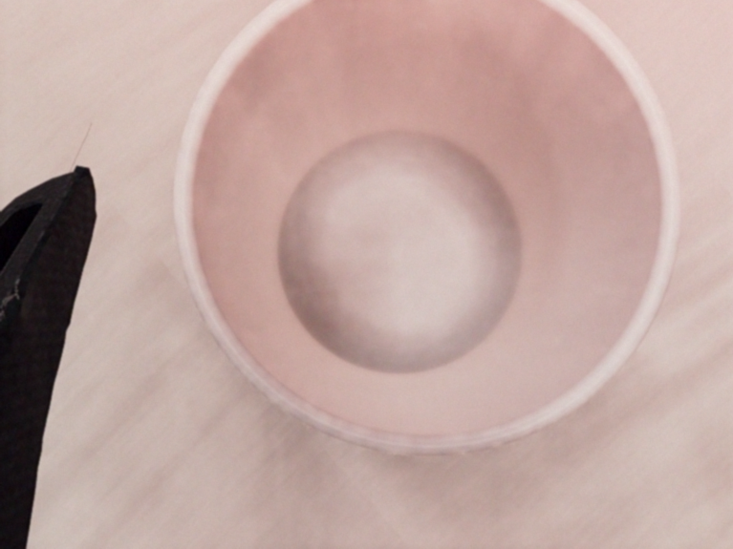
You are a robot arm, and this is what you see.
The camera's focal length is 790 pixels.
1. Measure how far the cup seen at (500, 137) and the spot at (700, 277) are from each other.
about 7.9 centimetres
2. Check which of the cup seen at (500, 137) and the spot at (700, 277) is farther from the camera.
the spot at (700, 277)
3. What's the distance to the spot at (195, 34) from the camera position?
about 21.9 centimetres
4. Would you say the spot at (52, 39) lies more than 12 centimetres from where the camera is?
yes
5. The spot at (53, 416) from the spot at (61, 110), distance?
about 8.4 centimetres
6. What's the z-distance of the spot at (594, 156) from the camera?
about 14.0 centimetres
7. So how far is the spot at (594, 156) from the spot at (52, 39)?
about 15.7 centimetres
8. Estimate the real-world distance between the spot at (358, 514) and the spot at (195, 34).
about 13.9 centimetres
